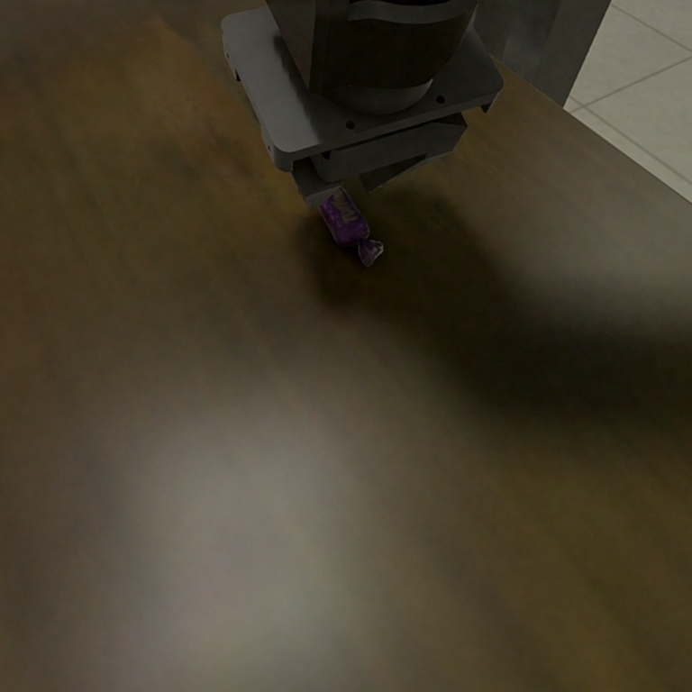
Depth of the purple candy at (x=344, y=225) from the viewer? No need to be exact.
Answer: 28 cm
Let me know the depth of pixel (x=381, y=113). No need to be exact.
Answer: 19 cm
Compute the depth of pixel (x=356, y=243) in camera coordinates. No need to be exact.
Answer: 29 cm
